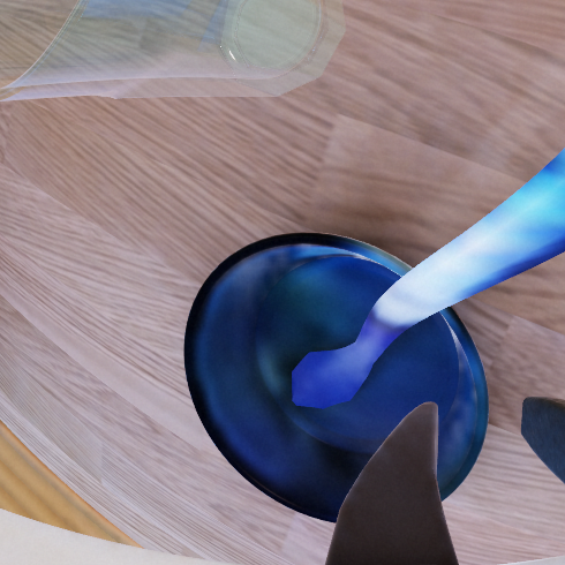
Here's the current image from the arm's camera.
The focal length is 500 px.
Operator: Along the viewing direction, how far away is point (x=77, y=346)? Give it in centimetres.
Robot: 31.4 centimetres.
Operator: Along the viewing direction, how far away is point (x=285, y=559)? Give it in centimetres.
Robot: 27.8 centimetres.
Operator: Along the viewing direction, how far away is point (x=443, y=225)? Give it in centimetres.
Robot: 18.5 centimetres.
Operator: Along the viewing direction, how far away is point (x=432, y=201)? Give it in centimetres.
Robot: 18.4 centimetres.
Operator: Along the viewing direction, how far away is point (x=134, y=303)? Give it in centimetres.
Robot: 27.6 centimetres.
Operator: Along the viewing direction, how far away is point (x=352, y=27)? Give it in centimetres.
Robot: 18.1 centimetres.
